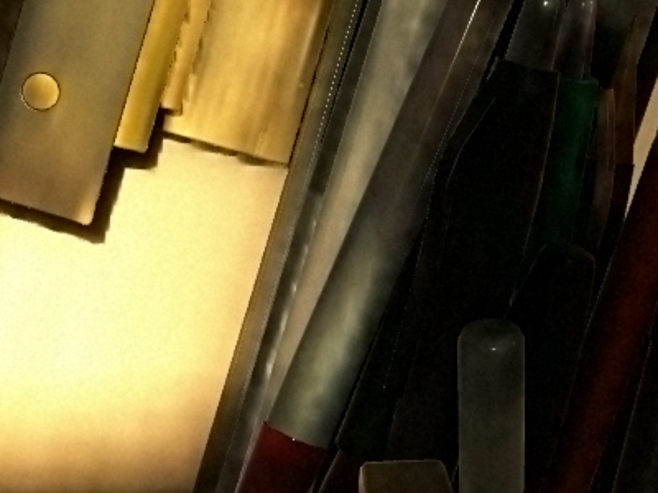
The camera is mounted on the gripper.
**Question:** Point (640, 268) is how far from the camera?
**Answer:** Looks like 26.1 centimeters.

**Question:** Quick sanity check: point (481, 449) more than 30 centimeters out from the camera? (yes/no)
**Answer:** No.

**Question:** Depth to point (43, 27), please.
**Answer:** It's roughly 28.0 centimeters from the lens.

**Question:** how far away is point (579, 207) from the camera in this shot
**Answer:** Looks like 27.2 centimeters.

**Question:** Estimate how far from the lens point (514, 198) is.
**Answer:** Roughly 25.5 centimeters from the viewpoint.

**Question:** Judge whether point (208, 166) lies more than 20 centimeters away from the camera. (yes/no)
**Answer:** Yes.

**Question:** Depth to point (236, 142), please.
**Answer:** Close to 29.6 centimeters.

